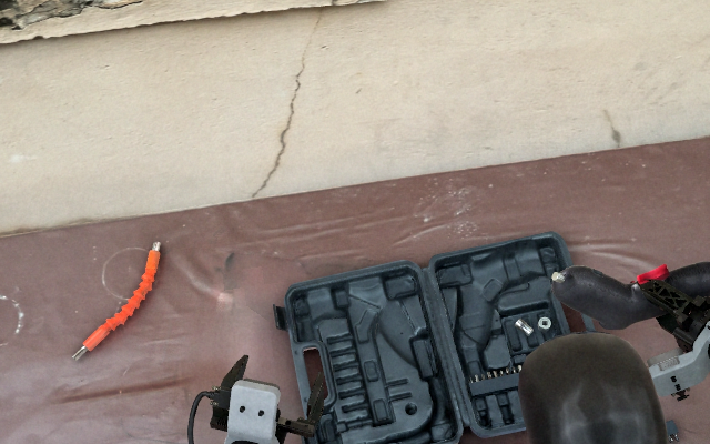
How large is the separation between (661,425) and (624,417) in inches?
1.52

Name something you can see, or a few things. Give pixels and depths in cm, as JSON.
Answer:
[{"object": "orange flexible shaft", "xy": [108, 325], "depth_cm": 148.8}, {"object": "grey bit holder strip", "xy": [492, 386], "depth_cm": 142.8}]

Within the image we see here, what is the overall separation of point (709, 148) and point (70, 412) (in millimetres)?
941

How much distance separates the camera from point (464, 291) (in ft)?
4.944

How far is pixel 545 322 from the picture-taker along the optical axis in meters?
1.469

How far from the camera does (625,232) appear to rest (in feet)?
5.073

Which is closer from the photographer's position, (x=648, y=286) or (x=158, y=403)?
(x=648, y=286)

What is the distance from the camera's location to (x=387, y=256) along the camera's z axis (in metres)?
1.539

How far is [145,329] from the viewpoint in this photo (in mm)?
1500

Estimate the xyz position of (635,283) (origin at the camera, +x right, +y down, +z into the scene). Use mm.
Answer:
(332, 73, 1350)

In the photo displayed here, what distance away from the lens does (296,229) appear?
5.124 feet

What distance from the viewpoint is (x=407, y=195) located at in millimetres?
1581

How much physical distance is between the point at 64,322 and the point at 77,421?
0.139m

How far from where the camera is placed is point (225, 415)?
1.246 m

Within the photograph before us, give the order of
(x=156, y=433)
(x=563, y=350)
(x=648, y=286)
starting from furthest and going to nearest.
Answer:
(x=156, y=433) > (x=648, y=286) > (x=563, y=350)

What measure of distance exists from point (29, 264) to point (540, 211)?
701 millimetres

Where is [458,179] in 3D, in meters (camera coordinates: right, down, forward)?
(0.145, -0.060, 1.591)

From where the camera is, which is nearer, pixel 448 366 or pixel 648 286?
pixel 648 286
